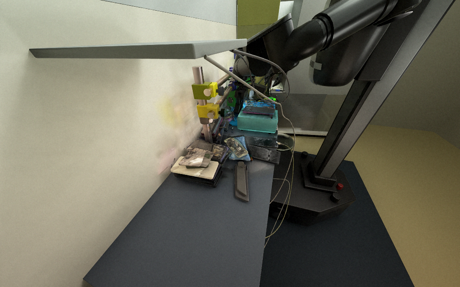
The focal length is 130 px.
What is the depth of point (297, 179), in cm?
107.9
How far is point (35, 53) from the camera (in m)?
0.194
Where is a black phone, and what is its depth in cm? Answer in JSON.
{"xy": [250, 141], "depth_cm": 67.1}
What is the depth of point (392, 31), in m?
0.468
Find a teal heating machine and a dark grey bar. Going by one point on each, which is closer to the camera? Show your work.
Teal heating machine: pixel (263, 124), depth ≈ 69.7 cm
Dark grey bar: pixel (241, 179), depth ≈ 48.2 cm
Comparison: 48.2 < 69.7
Closer to the camera: dark grey bar
